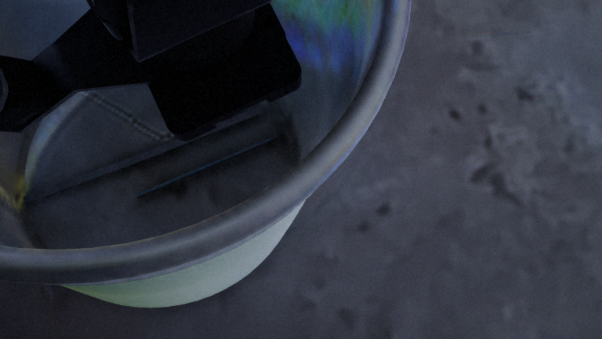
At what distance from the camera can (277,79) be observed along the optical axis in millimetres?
276

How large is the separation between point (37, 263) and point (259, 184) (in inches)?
11.41

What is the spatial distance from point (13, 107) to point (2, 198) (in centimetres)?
20.1

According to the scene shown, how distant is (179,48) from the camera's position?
0.252 metres

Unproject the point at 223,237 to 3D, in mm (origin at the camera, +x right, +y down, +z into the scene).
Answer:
(-28, 24, 223)

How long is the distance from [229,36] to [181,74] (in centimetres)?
3.2

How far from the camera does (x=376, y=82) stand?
0.249 meters

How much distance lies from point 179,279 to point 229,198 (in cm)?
17.2

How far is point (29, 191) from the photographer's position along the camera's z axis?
0.475 meters

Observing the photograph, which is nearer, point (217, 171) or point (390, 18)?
point (390, 18)

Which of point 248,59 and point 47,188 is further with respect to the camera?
point 47,188

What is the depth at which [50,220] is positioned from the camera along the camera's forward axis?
469 mm

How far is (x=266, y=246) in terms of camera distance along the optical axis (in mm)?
373

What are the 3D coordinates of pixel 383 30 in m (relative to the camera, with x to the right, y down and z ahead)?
(0.035, -0.059, 0.261)

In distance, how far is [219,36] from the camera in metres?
0.253

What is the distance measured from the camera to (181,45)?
249mm

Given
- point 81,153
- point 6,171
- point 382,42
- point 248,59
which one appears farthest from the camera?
point 81,153

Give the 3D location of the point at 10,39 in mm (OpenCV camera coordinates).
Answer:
(-200, -89, 426)

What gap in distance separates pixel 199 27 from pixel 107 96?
1.035 feet

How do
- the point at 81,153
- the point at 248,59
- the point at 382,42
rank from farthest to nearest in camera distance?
the point at 81,153, the point at 248,59, the point at 382,42

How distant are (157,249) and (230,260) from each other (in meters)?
0.112

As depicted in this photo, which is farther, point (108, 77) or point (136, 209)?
point (136, 209)

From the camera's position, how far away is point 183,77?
0.908 ft
